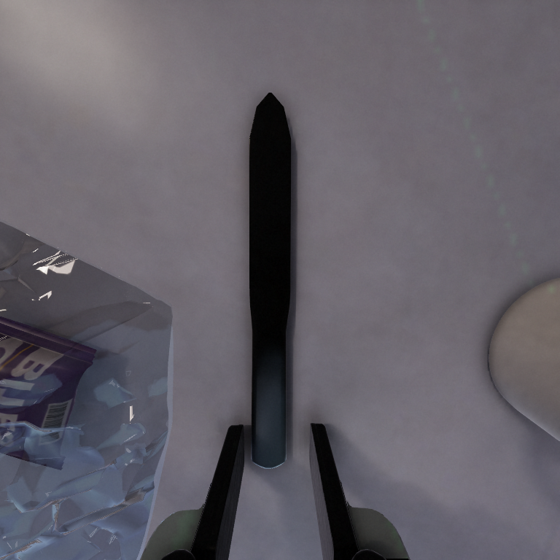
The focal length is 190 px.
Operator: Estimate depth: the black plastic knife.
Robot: 0.076 metres
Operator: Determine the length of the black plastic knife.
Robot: 0.155 metres
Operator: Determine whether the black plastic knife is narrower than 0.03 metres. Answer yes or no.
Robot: yes
